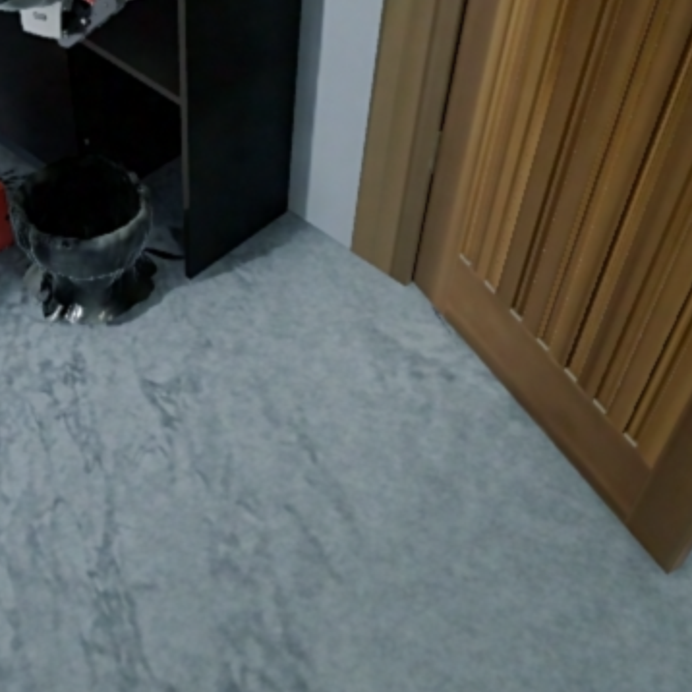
what depth is the lined trash bin at 93,248 at
[a] 7.88 m [b] 4.16 m [c] 2.20 m [d] 14.93 m
[c]
depth of the surface at 60,219
[a] 2.42 m [b] 1.68 m
[a]
Estimate the camera's range to the surface at 658,22.
[a] 2.67 m [b] 1.00 m [c] 1.64 m
[c]
Which has more distance from the camera: the surface at 578,383 or the surface at 80,28?
[a] the surface at 80,28 [b] the surface at 578,383
[b]
how about the surface at 453,229, is it farther than 5 m from the camera
[a] No [b] Yes
[a]
